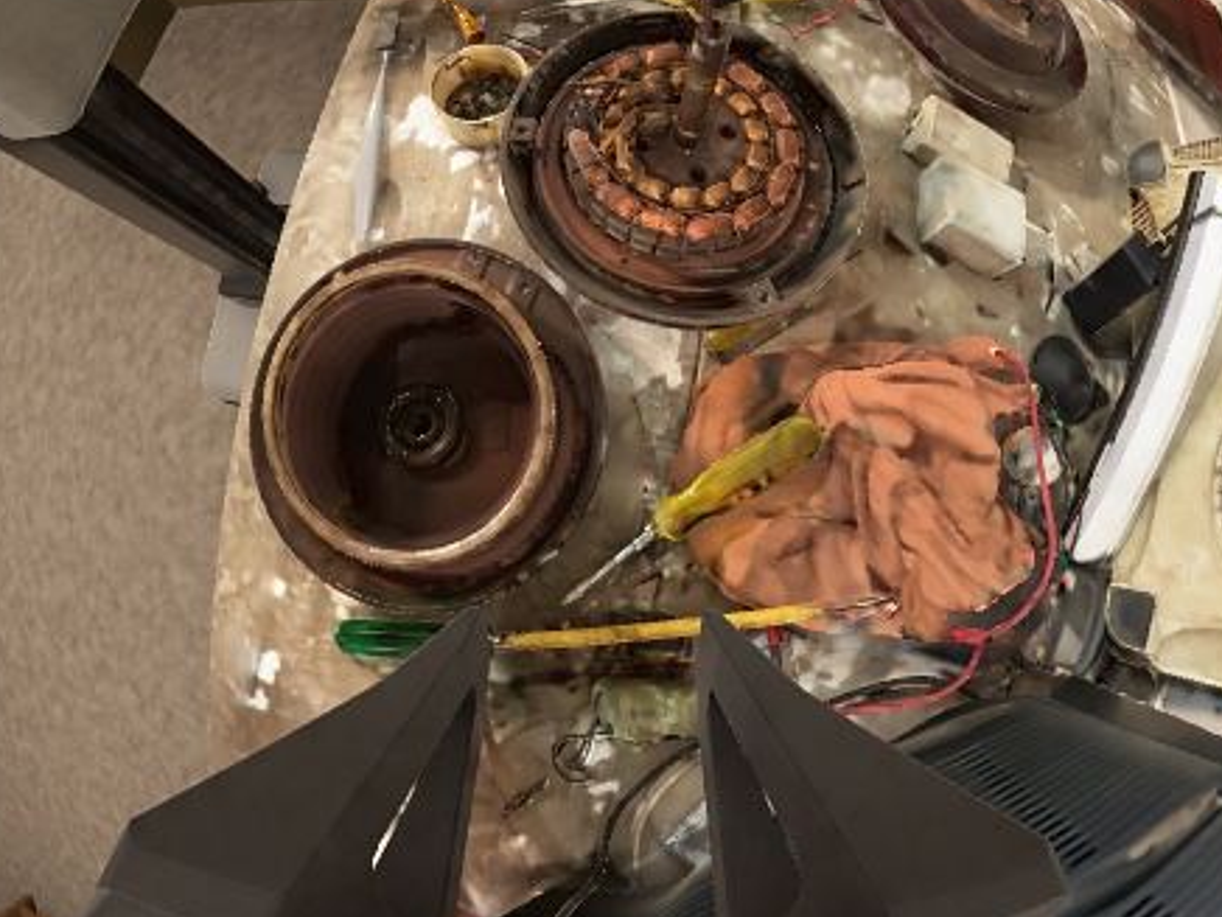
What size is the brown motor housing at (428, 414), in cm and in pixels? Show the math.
Actual size ≈ 19.7 cm
Endpoints: (428, 238), (428, 613)
Size in the image = 613 - 238 = 375 px
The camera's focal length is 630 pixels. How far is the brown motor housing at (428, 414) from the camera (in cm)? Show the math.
Depth = focal length · actual size / size in the image = 630 · 19.7 / 375 = 33.1 cm
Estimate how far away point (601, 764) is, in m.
0.336
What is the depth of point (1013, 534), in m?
0.285
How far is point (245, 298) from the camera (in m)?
0.847
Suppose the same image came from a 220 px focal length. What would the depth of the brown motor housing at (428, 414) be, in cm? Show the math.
Depth = focal length · actual size / size in the image = 220 · 19.7 / 375 = 11.6 cm
